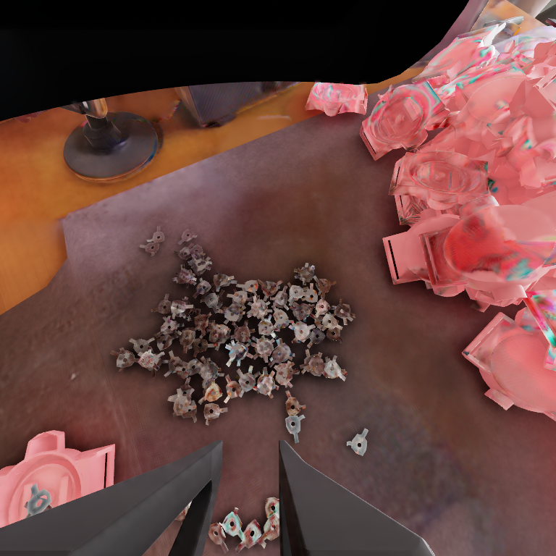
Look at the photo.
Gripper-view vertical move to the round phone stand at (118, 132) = Up
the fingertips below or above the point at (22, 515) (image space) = Above
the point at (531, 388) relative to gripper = 15.0 centimeters to the right, 2.2 centimeters up and 1.8 centimeters forward
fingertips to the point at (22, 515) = 11.7 centimeters to the left, 3.9 centimeters down and 1.7 centimeters forward
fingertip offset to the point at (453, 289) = 12.3 centimeters to the right, 7.7 centimeters up and 3.1 centimeters forward
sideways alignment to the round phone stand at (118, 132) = 12.7 centimeters to the left
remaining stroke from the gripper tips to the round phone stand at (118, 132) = 6.6 centimeters
